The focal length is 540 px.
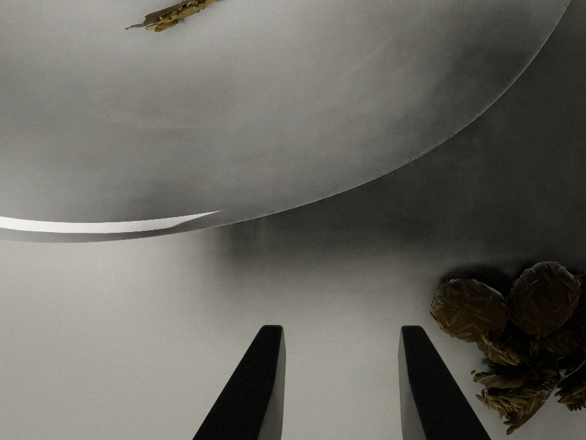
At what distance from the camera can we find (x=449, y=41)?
0.423 ft

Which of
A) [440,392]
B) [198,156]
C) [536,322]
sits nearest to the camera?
[440,392]

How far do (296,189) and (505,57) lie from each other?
60 mm

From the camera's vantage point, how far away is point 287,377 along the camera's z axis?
210 millimetres

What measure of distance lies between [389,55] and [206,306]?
10.9 cm

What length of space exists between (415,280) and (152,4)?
123 mm

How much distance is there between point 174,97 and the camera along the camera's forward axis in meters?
0.15

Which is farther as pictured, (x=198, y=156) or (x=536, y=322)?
(x=536, y=322)

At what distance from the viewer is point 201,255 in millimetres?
189

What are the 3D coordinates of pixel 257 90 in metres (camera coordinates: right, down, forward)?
(-0.009, -0.035, 0.147)

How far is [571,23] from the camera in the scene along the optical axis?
15.9 centimetres

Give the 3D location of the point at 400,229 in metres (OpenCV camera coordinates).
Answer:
(0.038, 0.003, 0.186)

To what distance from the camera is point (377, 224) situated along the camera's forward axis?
18.5 cm

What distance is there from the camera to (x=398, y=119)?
5.22 inches

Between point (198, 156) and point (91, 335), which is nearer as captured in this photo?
point (198, 156)

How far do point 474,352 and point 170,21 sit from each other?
6.23 inches

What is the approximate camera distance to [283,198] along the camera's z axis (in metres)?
0.14

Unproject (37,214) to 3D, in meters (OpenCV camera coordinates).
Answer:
(-0.062, -0.001, 0.140)

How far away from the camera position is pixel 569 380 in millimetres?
187

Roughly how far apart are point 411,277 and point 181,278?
81 mm

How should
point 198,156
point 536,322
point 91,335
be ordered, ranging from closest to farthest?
point 198,156
point 536,322
point 91,335

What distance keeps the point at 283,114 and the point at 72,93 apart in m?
0.06

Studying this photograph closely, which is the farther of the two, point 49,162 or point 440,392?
point 49,162
